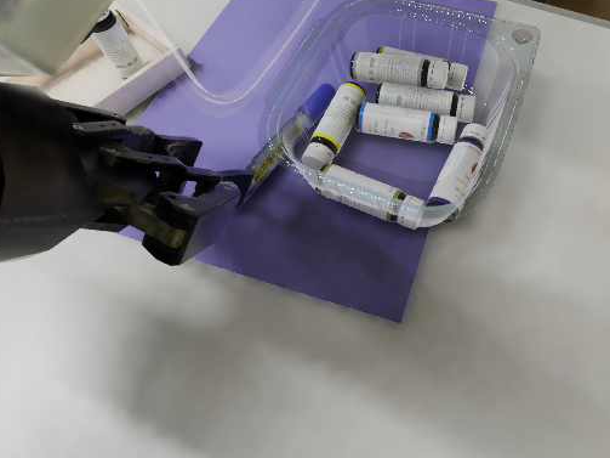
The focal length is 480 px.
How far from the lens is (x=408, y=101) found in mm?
354

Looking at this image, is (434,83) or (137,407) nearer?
(137,407)

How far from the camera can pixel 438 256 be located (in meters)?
0.32

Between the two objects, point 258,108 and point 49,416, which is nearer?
point 49,416

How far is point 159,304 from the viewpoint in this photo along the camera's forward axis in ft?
1.14

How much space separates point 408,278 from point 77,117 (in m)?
0.22

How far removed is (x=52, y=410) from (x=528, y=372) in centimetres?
28.5

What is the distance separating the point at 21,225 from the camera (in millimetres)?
196

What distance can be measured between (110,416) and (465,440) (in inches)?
8.16

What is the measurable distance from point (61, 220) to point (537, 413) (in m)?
0.26

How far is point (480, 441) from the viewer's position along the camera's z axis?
0.895 ft

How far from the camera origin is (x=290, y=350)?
0.32 meters

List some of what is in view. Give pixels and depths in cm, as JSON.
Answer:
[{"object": "yellow banded bottle", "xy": [347, 105], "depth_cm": 35.9}]

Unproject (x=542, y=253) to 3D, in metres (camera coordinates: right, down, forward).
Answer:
(0.166, 0.016, 0.309)

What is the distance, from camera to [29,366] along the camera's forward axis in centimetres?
34.4

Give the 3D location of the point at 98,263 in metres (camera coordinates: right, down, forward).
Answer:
(-0.138, 0.020, 0.369)

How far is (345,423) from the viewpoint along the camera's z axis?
292mm
